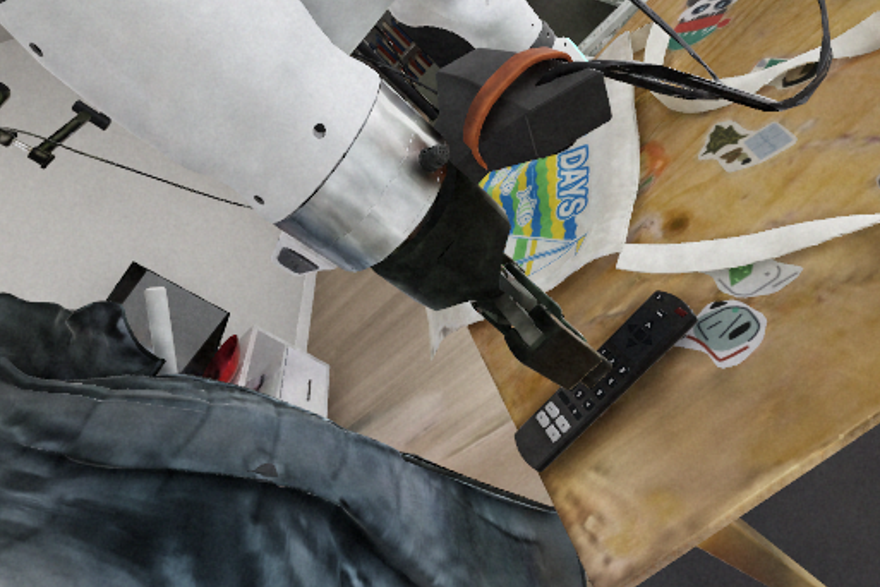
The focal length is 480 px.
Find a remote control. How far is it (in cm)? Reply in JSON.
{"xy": [647, 342], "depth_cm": 32.9}
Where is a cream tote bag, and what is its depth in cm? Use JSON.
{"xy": [549, 199], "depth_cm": 50.8}
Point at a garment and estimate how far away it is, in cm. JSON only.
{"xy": [319, 582], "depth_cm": 35.5}
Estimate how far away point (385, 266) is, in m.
0.24
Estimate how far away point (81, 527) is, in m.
0.28
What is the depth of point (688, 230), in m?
0.37
